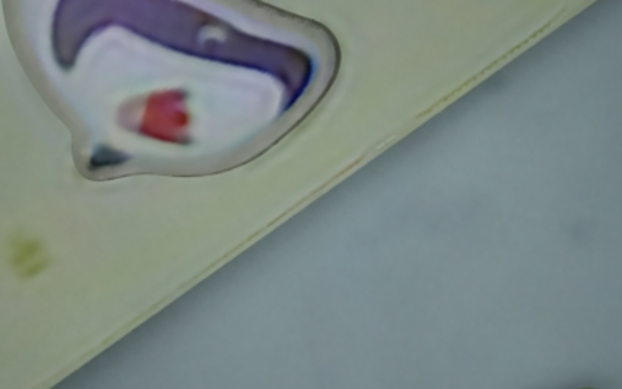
Along the viewing direction, how far away is the spot at pixel column 161, row 182?
A. 107 mm
B. 186 mm
C. 61 mm
B
What's the camera's distance to the spot at pixel column 206, row 120?
A. 191 mm
B. 417 mm
A
I'd like the distance from the camera to the spot at pixel column 514, row 136.
A. 210 mm
B. 353 mm
A
